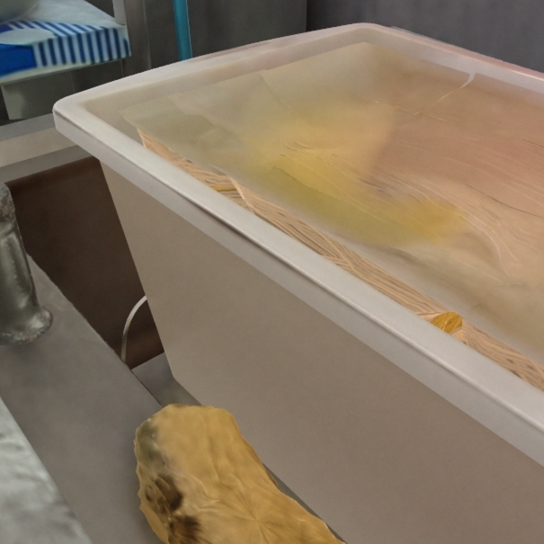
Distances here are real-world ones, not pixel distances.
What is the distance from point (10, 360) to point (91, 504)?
0.111 m

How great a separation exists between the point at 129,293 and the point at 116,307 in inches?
0.76

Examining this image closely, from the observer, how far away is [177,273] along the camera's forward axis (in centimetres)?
49.6

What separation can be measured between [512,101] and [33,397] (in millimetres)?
457

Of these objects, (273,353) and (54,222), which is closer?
(273,353)

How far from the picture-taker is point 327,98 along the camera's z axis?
584mm

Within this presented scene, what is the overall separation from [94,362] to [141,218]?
0.169 metres

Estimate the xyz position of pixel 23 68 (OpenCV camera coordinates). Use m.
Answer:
(-0.278, -0.228, 0.700)

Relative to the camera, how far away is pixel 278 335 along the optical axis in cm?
41.4

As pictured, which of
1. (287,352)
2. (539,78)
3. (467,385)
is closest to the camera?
(467,385)

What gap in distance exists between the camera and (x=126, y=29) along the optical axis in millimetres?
747

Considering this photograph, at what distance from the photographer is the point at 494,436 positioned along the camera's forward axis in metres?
0.291

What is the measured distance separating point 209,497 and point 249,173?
0.255 meters

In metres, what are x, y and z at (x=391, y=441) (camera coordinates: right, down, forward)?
(0.071, 0.101, 0.369)

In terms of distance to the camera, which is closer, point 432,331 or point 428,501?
point 432,331

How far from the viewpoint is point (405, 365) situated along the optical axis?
0.284 metres

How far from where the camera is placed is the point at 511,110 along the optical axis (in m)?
0.536

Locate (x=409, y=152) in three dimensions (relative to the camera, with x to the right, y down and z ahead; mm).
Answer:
(111, -96, 490)

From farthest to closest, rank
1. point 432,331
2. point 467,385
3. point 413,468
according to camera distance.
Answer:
point 413,468, point 432,331, point 467,385

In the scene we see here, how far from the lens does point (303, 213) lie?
395mm

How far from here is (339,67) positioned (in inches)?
24.40

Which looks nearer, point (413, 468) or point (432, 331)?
point (432, 331)

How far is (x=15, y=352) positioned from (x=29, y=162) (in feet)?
0.776
